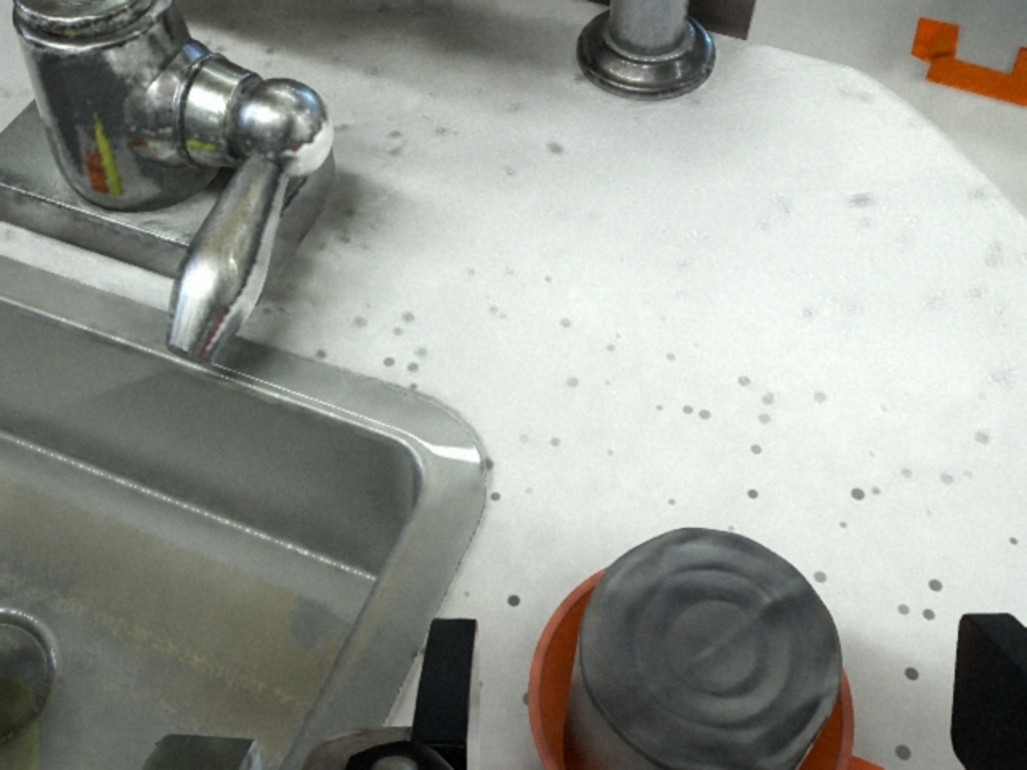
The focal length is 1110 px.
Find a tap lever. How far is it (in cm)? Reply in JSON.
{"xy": [214, 302], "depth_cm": 26.4}
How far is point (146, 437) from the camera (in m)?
0.33
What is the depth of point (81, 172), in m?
0.29
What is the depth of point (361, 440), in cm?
28.1
